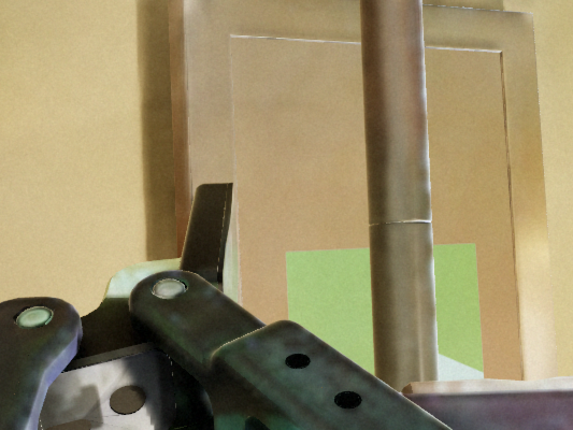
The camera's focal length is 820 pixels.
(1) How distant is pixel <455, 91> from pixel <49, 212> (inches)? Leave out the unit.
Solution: 9.1
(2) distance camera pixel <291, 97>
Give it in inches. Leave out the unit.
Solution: 16.7
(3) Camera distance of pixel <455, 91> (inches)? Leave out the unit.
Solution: 18.2
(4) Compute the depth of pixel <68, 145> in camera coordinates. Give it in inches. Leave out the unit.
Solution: 15.6
